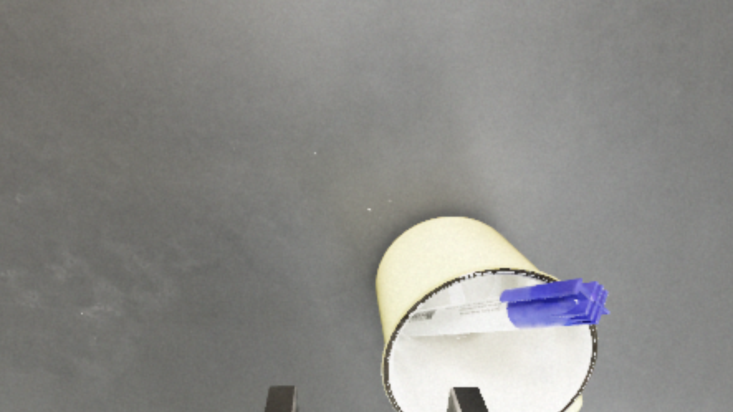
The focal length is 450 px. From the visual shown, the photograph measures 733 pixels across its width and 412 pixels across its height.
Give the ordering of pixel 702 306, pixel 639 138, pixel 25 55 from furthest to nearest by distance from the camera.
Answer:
pixel 702 306 → pixel 639 138 → pixel 25 55

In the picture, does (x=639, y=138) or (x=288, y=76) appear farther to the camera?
(x=639, y=138)

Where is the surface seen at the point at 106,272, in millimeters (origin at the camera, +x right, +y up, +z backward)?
(-161, -41, -263)

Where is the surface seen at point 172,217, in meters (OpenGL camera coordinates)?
(-0.115, -0.007, -0.256)

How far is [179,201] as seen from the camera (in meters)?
0.253

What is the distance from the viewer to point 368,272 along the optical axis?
0.278 m

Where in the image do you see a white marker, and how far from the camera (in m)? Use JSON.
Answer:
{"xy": [447, 316], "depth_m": 0.229}

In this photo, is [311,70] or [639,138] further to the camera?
[639,138]

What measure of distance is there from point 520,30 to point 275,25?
0.125 meters

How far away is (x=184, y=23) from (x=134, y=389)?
238 mm

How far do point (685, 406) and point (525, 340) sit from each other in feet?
0.584

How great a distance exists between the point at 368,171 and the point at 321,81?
55mm

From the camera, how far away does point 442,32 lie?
0.778ft

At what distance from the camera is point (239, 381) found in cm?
29.6

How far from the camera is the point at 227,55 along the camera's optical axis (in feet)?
0.758

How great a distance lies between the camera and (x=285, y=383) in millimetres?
300

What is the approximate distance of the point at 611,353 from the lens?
313 millimetres

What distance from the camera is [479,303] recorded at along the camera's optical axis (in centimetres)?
21.2
